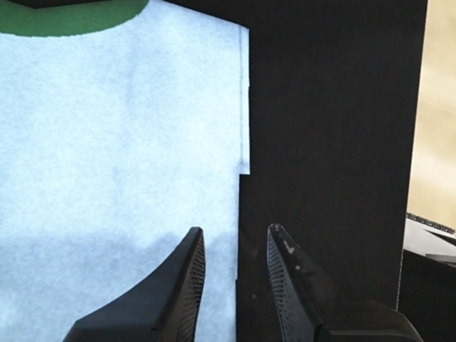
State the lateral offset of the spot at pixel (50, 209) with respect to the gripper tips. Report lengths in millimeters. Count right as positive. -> -109
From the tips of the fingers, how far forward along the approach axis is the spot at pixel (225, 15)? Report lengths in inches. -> 5.3
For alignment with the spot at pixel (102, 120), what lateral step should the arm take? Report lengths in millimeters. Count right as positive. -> -87
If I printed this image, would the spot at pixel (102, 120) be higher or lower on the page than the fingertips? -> higher
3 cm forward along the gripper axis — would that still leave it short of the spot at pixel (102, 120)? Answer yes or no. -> yes
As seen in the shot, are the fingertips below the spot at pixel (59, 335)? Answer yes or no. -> no
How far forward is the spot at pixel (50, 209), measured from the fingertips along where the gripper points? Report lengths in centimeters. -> 2.6
